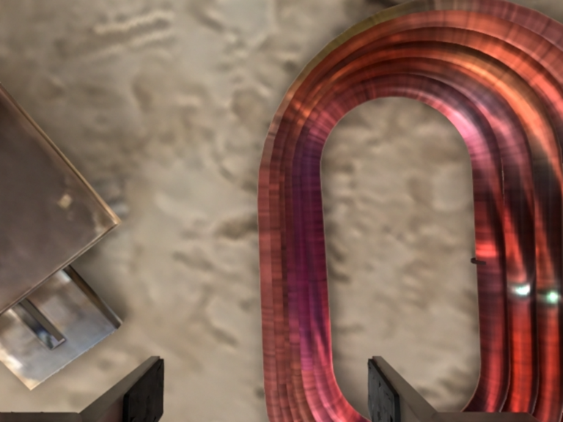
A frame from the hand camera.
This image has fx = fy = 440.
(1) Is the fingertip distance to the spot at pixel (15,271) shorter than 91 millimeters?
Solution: no
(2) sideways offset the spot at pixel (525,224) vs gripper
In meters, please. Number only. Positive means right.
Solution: +0.133
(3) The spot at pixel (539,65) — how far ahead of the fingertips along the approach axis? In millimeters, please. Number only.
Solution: 28
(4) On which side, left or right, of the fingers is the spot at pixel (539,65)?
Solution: right
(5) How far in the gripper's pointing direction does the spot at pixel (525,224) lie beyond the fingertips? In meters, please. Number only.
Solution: 0.034
